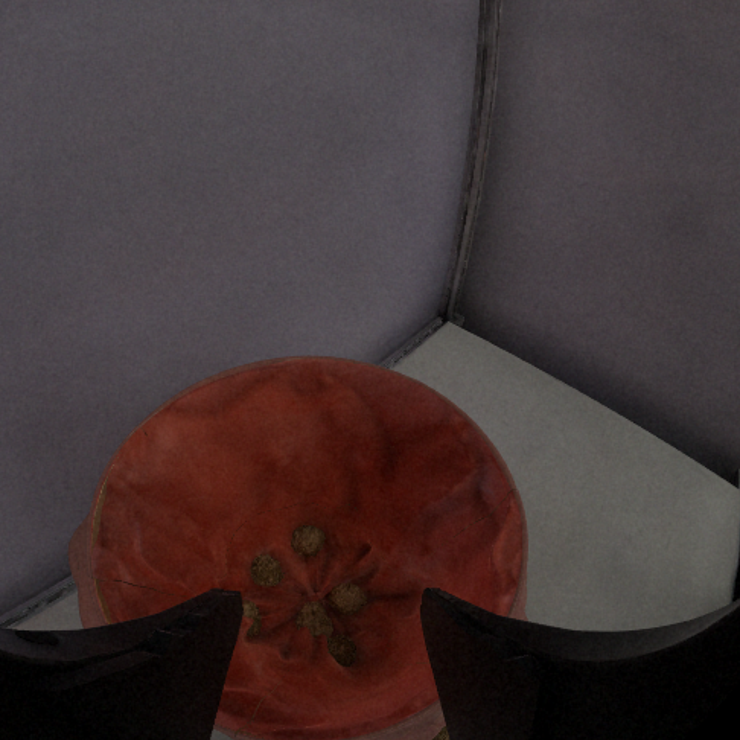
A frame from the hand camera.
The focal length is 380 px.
distance camera point (x=545, y=515)
(in m) Answer in JSON.
=> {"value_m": 0.443}
Point (x=555, y=299): more than 0.9 meters from the lens or not? Answer in JSON.
=> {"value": false}
Report the depth value at point (x=419, y=54). (in m) Answer in JSON.
=> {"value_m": 0.348}
Estimate how far from the lens point (x=308, y=125) is. (in m) Answer in JSON.
=> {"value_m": 0.297}
Okay, point (x=596, y=538) versus point (x=536, y=212): which one's closer to the camera? Answer in JSON.
=> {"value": "point (x=596, y=538)"}
how far is point (x=555, y=299) from point (x=488, y=379) in real life
(in m) Answer in JSON.
=> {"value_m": 0.198}
Find the distance between point (x=488, y=379) and the camera. (in m) Answer in JSON.
=> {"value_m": 0.625}
